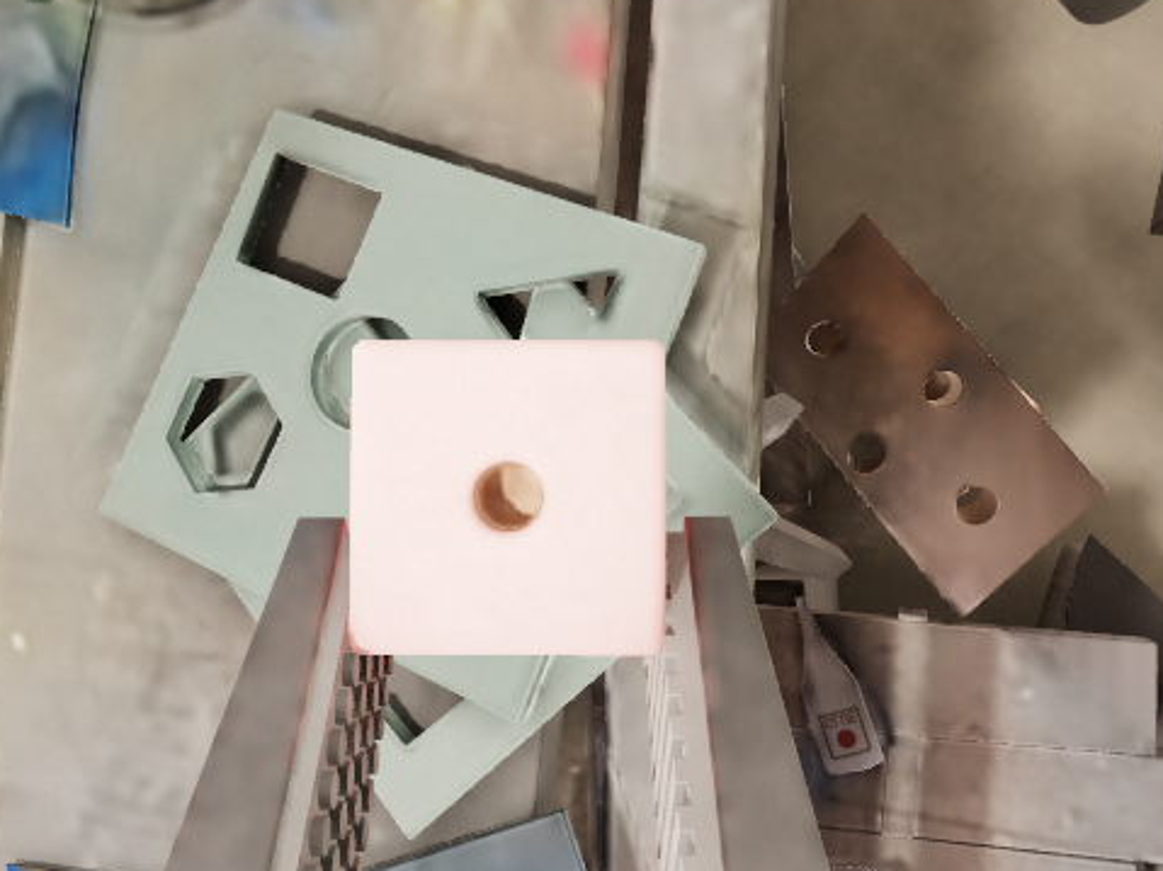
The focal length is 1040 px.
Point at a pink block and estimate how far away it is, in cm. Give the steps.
Location: (547, 530)
Edges: (349, 497), (664, 497)
Span in pixels = 664 - 349 = 315 px
True span: about 2.9 cm
Distance from the camera = focal length * true span / span in pixels = 1040 * 2.9 / 315 = 9.6 cm
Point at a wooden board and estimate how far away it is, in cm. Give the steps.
Location: (1035, 486)
Edges: (799, 284), (1034, 554)
Span in pixels = sqrt((1034 - 799)^2 + (554 - 284)^2) = 358 px
True span: about 17.5 cm
Distance from the camera = focal length * true span / span in pixels = 1040 * 17.5 / 358 = 50.8 cm
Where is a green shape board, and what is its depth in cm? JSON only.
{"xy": [450, 221], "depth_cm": 25.2}
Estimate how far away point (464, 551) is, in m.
0.096
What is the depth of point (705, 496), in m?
0.236
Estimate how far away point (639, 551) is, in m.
0.096
